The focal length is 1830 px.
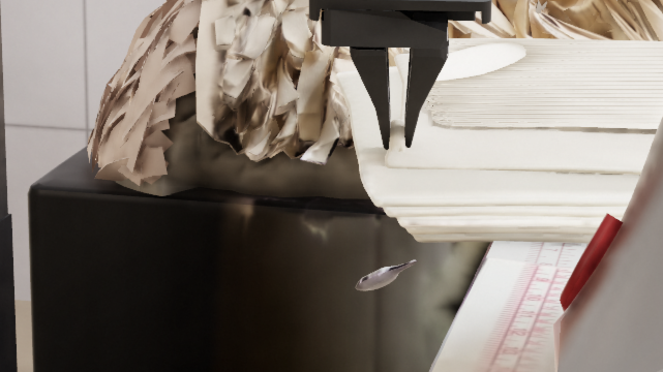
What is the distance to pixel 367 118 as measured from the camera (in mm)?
1175

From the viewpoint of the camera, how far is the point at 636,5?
1949 mm

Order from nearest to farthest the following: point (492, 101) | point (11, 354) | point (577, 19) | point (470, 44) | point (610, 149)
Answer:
point (610, 149), point (492, 101), point (470, 44), point (11, 354), point (577, 19)

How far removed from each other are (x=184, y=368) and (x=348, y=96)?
2.273 ft

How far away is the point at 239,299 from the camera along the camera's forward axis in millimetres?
1834

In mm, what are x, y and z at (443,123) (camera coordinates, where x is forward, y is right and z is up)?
(1131, 69, 39)

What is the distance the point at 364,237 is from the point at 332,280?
0.057 m

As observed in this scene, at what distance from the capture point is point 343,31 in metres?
1.023

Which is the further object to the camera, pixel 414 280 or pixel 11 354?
pixel 414 280

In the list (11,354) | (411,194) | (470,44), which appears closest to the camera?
(411,194)

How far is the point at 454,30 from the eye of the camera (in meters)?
1.869

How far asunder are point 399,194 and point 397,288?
0.800 meters

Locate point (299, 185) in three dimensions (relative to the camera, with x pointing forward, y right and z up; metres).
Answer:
(1.812, -0.032, 0.001)

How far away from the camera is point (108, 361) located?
1883mm

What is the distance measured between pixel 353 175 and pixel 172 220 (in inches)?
7.42

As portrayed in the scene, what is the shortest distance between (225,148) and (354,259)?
0.556 feet

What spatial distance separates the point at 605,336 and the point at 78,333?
1.246 metres

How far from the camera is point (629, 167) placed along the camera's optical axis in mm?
1033

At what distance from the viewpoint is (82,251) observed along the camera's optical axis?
6.098ft

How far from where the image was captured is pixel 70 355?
1.891 metres

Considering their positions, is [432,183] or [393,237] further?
[393,237]

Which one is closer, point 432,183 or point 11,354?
point 432,183

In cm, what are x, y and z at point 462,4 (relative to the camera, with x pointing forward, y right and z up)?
(101.5, 7.3, 10.0)
